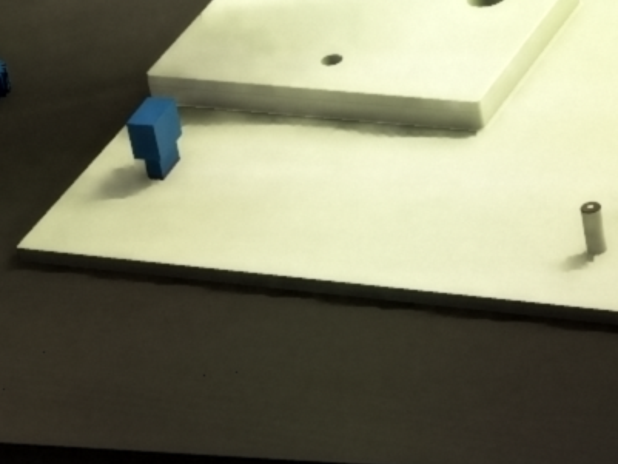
Depth reading at the blue rectangular plug located at (154, 144), in meters? Reply in plain English.
Answer: I'd say 1.58 m.
Range to the point at (406, 104), in meters? Reply in plain English.
Answer: 1.59 m or so.
What is the distance between the camera and the point at (601, 395), in meters? Reply in plain English.
Answer: Estimated at 1.42 m.
Camera-to-point at (461, 121) range, in meters? Reply in plain English.
Answer: About 1.58 m from the camera.
